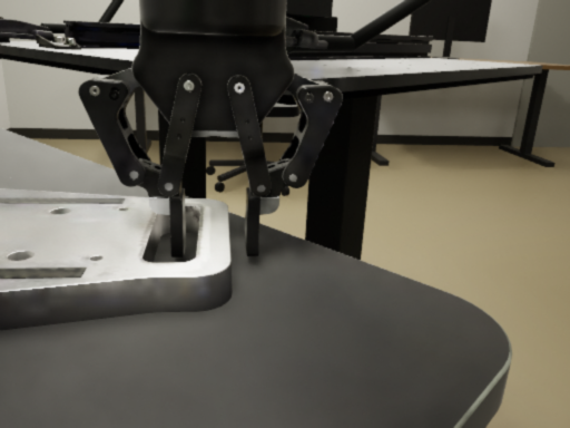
What's the distance to point (174, 33) from the camera position?
1: 0.17 m
2: 0.38 m
3: 0.25 m
Answer: 3: 0.25 m
What's the distance to point (198, 298) from the camera position?
1: 0.14 m
2: 0.25 m
Answer: 2: 0.25 m
What's the distance to point (244, 116) from the camera position?
1: 0.43 m
2: 0.27 m
Answer: 2: 0.27 m
What's the distance to point (302, 180) from the camera position?
1: 0.19 m
2: 0.29 m
3: 0.66 m
4: 0.43 m
Answer: 2: 0.29 m
What's the distance to point (295, 93) from the camera position?
1: 0.55 m
2: 0.28 m
Answer: 2: 0.28 m
What's the distance to point (25, 23) from the camera position?
1: 0.41 m
2: 2.97 m
3: 0.79 m
4: 1.53 m
Answer: 3: 0.79 m
How far off is point (431, 80) from whoever took this picture?
1: 0.78 m
2: 1.65 m
3: 0.54 m
4: 1.13 m
Answer: 3: 0.54 m
